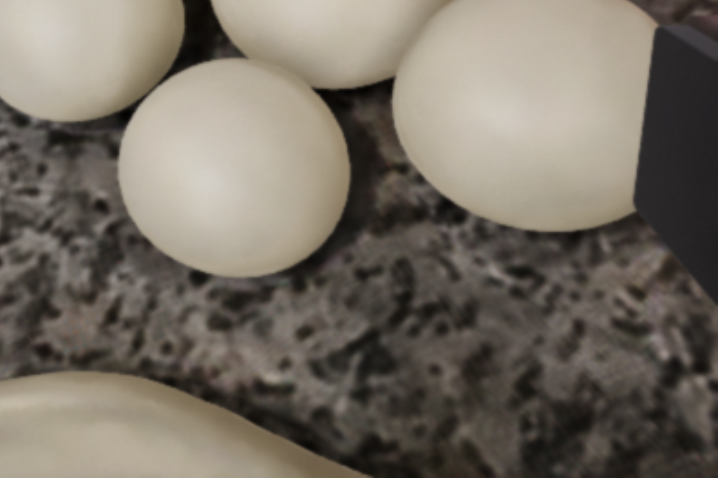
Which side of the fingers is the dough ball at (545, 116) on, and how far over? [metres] right 0.053
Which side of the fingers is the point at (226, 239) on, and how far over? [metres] left 0.013
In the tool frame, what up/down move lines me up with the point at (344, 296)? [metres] down 0.077
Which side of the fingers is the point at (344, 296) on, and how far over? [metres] right 0.013
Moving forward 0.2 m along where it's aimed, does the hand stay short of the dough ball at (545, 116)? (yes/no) No
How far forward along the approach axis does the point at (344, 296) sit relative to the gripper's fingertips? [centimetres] 8.8
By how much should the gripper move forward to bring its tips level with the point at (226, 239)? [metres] 0.076
